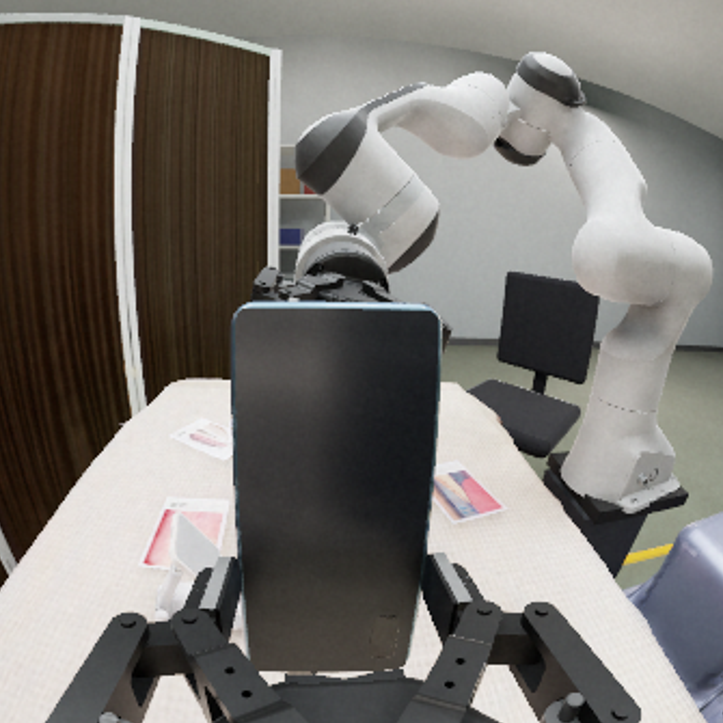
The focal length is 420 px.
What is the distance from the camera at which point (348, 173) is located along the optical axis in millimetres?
390

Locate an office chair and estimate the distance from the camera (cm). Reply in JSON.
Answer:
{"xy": [529, 342], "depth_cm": 165.9}

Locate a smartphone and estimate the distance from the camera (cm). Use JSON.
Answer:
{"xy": [318, 551], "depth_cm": 14.6}

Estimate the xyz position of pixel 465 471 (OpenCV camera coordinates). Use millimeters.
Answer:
(166, 172, 632)

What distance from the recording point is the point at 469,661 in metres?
0.084

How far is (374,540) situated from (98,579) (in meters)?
0.392

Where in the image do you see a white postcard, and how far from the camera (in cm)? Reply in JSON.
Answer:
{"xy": [214, 437], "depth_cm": 68.7}

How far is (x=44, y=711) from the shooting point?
0.185m

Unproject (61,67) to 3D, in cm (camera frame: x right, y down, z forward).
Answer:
(-75.3, -77.6, 68.9)

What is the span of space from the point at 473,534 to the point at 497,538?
1.26 inches

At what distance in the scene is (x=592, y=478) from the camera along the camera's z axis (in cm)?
53.5

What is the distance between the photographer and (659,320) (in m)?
0.478

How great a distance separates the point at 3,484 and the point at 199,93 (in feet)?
4.319

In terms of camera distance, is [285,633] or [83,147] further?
[83,147]

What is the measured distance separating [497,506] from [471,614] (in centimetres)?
47.9

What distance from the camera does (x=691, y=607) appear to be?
37.6cm

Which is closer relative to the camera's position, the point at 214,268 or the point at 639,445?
the point at 639,445

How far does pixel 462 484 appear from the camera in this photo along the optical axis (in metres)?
0.598

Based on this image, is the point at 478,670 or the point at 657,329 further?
the point at 657,329

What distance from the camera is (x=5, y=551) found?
0.856m
